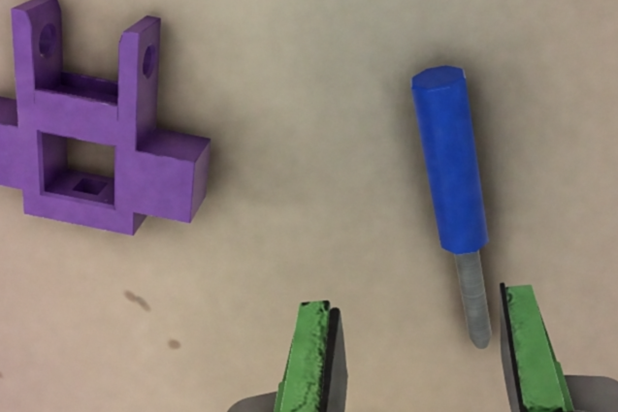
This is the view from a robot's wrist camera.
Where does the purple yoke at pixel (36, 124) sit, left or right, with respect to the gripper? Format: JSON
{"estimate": "left"}

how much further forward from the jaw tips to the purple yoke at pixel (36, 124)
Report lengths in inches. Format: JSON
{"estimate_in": 2.1}

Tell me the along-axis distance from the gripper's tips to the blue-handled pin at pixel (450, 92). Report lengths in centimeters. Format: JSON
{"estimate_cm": 4.8}

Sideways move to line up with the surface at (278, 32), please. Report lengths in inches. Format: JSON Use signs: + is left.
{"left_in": 1.7}

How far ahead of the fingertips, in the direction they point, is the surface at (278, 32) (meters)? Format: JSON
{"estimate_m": 0.068}

